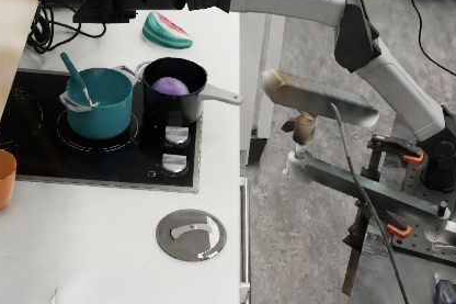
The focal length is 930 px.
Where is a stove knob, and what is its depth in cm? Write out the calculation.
Pixel: (182, 133)
Endpoints: (164, 135), (188, 135)
Span in pixels = 188 - 164 = 24 px
True span ≈ 4.2 cm
Distance = focal length * true span / span in pixels = 930 * 4.2 / 24 = 162.8 cm
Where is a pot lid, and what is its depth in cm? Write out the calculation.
Pixel: (196, 226)
Endpoints: (155, 235), (226, 235)
Span in pixels = 226 - 155 = 71 px
True span ≈ 11.2 cm
Distance = focal length * true span / span in pixels = 930 * 11.2 / 71 = 146.7 cm
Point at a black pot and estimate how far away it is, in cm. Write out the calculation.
Pixel: (161, 111)
Endpoints: (182, 58), (197, 119)
Span in pixels = sqrt((197 - 182)^2 + (119 - 58)^2) = 63 px
True span ≈ 11.7 cm
Distance = focal length * true span / span in pixels = 930 * 11.7 / 63 = 172.7 cm
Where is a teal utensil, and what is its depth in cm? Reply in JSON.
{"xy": [68, 64], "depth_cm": 160.3}
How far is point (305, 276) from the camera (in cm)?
260.3
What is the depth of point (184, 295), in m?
1.368
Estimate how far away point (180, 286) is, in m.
1.380
